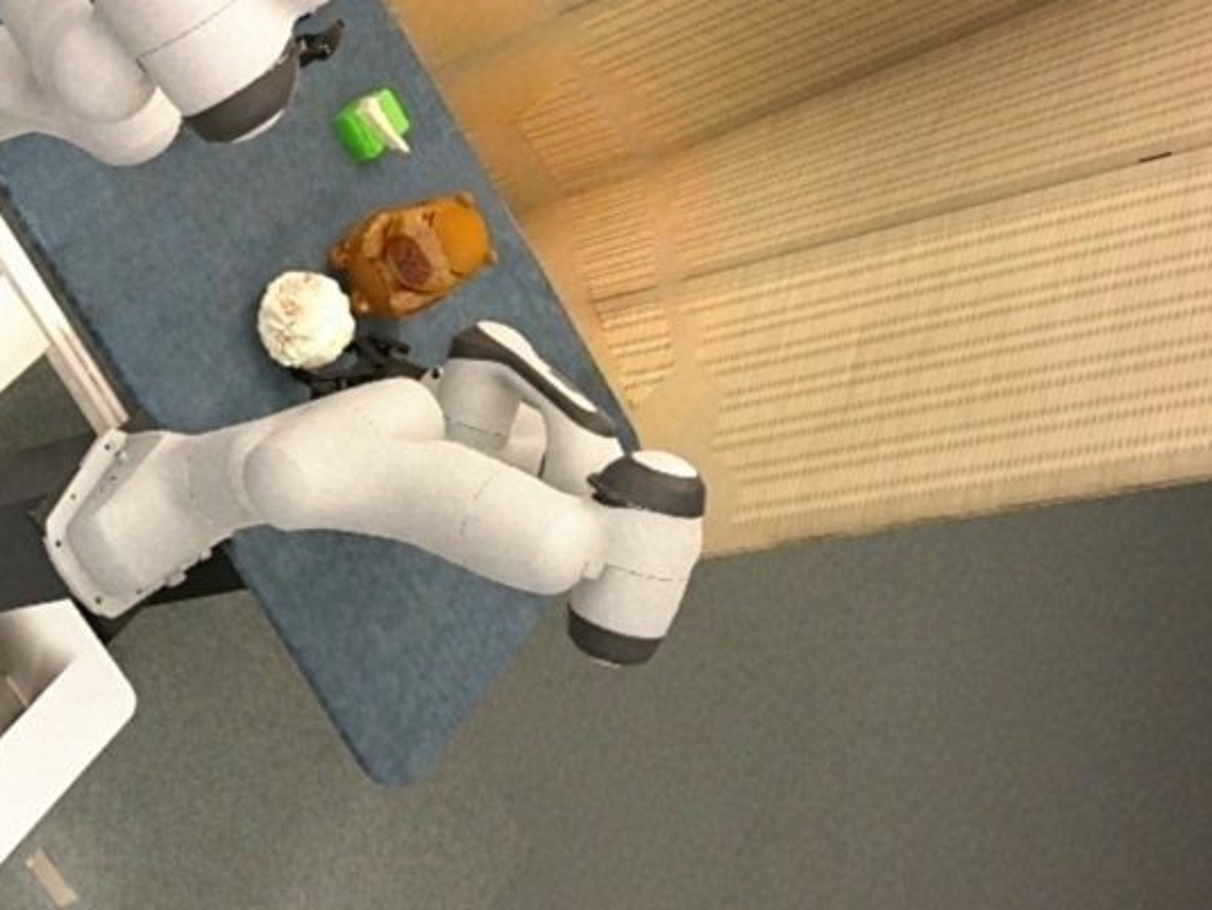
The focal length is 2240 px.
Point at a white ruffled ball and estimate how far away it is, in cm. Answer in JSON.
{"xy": [312, 316], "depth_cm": 267.2}
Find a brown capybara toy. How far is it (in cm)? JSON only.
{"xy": [416, 248], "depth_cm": 274.6}
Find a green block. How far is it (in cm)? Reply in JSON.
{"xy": [362, 148], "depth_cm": 288.9}
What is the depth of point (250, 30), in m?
1.859
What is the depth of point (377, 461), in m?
2.232
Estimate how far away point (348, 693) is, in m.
2.721
